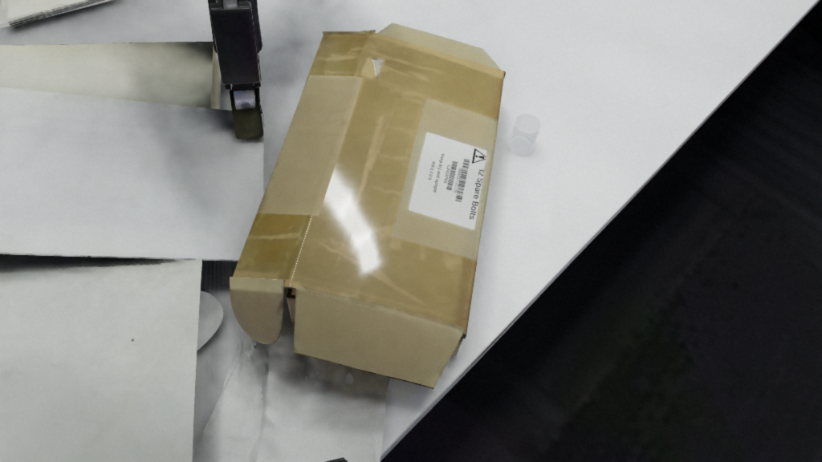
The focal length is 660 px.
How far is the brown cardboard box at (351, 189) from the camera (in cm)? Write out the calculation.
Actual size ≈ 15.7 cm
Edges: (273, 169), (482, 224)
Size in the image = √((482 − 273)² + (224 − 169)²) = 216 px
Distance = focal length × actual size / size in the image = 660 × 15.7 / 216 = 48.0 cm
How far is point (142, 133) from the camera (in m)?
0.496
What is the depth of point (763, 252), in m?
1.424
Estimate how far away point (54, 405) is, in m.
0.390
